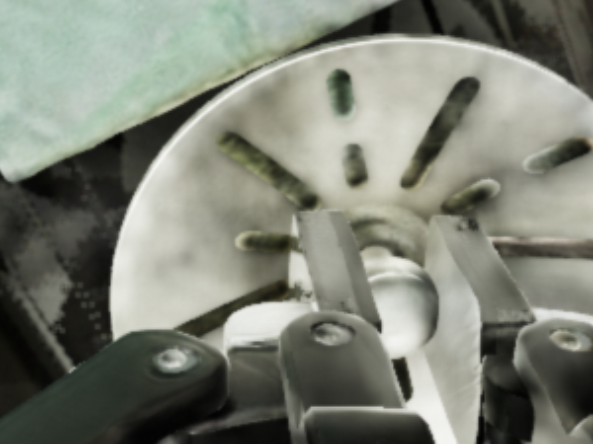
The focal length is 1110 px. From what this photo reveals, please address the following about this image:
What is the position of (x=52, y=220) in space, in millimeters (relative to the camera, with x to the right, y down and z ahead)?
(-43, 0, 194)

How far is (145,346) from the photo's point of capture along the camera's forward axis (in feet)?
0.404

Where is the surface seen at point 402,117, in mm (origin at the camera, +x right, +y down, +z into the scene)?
(15, -15, 165)

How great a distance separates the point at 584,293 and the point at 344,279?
47mm

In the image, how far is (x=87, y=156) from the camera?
18.8cm

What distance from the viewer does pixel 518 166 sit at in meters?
0.169

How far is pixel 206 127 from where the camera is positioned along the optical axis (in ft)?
0.511

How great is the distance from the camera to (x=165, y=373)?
4.67 inches

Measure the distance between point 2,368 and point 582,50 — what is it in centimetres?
11.2

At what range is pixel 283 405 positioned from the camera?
0.125 m

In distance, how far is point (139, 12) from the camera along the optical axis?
0.160 metres

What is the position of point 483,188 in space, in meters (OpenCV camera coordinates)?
(0.028, -0.005, 0.174)

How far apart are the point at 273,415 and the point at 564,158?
0.066m

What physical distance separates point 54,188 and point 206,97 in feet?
0.103

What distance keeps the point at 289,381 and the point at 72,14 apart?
0.070 meters

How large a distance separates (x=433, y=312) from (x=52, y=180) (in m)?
0.070

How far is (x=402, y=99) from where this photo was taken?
0.531ft

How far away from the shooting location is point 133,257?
0.163 metres
